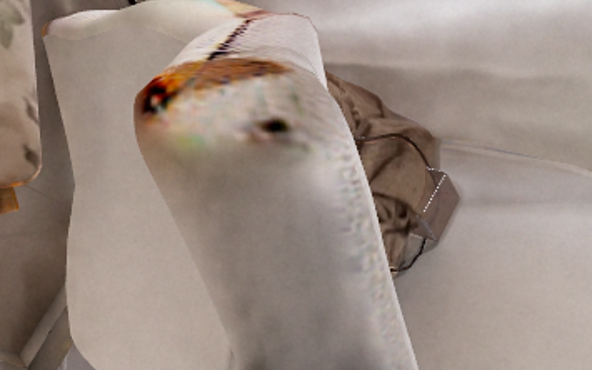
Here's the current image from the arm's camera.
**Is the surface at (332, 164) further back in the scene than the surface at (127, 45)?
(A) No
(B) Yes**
A

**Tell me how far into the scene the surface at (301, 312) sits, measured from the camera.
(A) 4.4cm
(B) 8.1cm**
B

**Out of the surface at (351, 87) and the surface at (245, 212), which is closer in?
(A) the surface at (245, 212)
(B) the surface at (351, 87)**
A

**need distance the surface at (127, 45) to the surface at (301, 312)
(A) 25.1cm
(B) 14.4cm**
B

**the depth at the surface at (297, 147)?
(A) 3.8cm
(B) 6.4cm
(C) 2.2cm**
B

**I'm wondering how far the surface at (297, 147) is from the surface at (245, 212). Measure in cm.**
1.3cm

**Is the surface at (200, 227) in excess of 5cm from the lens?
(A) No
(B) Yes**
B

